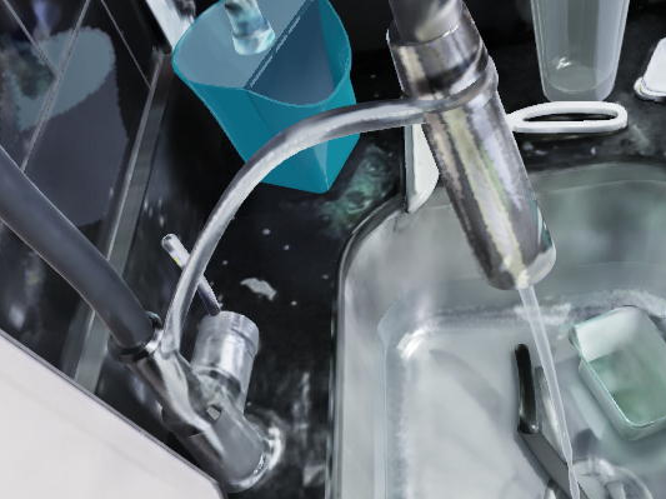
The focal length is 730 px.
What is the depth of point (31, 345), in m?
0.423
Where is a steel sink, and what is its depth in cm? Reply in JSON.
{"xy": [427, 250], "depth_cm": 66.7}
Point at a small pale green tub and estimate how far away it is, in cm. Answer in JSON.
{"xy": [626, 342], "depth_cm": 65.5}
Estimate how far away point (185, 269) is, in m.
0.336
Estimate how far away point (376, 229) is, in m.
0.632
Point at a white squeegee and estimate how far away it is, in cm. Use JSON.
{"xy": [594, 106], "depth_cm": 60.5}
